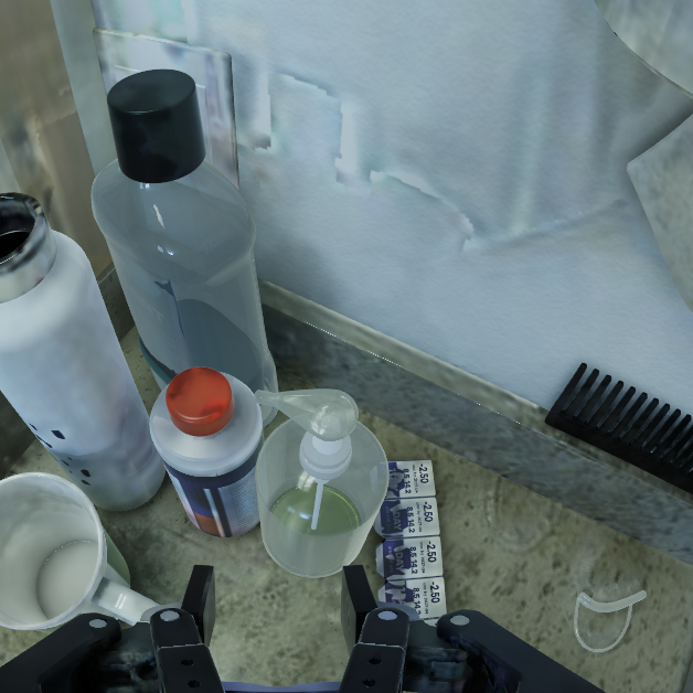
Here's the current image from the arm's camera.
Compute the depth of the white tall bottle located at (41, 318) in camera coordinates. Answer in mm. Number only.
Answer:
221
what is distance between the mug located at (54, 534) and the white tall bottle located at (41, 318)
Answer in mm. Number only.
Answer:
203
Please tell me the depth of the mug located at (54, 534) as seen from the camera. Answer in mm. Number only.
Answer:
348
